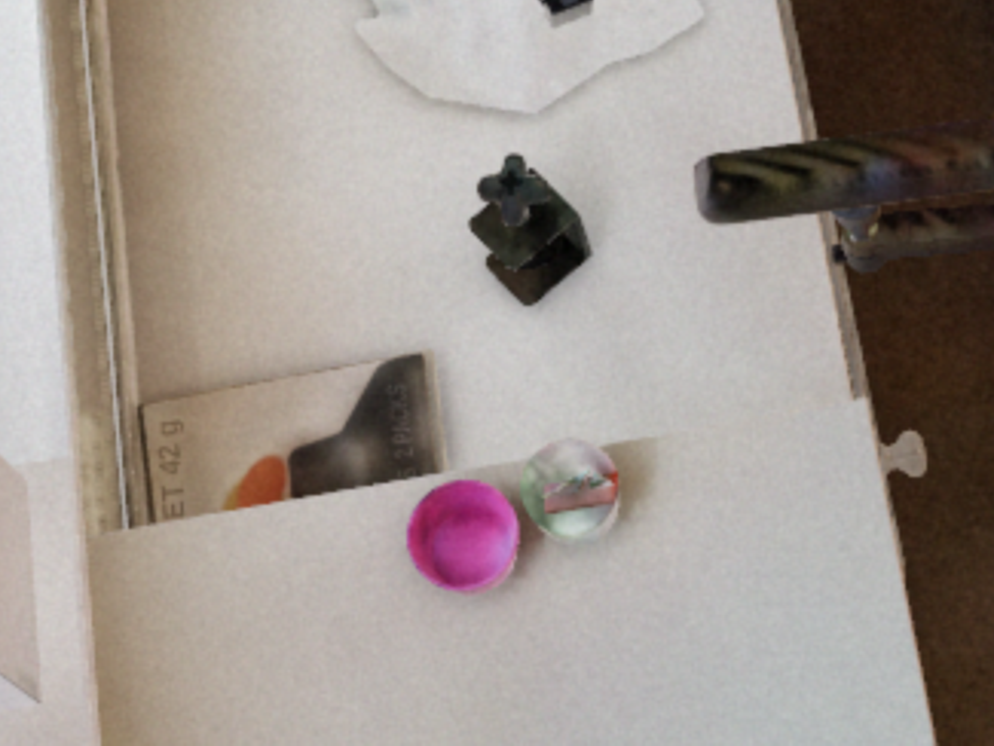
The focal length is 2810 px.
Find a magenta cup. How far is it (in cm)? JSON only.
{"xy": [451, 545], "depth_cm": 148.6}
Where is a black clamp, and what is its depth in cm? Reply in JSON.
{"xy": [539, 252], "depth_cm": 174.0}
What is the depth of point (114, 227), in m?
1.814
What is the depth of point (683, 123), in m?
1.810
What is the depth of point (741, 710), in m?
1.439
